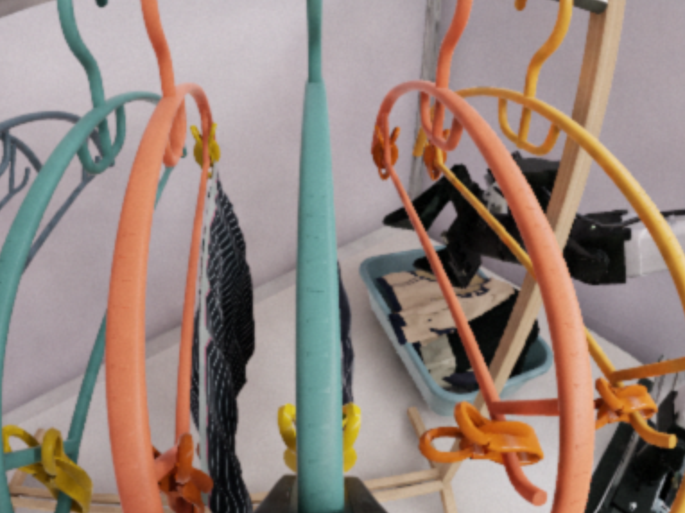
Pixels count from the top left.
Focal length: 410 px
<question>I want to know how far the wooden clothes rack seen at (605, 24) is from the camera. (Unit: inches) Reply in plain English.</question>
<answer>Maybe 6.8 inches.</answer>
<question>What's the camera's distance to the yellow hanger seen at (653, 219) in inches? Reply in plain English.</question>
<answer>Maybe 4.8 inches.</answer>
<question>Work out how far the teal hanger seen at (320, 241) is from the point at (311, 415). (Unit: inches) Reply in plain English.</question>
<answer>My estimate is 1.7 inches.</answer>
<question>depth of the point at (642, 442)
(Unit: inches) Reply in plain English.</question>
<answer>The camera is 20.4 inches from the point at (642, 442).</answer>
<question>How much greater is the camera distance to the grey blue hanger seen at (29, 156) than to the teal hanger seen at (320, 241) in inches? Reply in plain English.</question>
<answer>About 8.6 inches further away.</answer>
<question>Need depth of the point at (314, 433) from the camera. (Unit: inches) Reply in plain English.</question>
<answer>Maybe 3.2 inches.</answer>
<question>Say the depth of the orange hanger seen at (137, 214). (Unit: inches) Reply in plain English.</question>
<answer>Close to 4.3 inches.</answer>
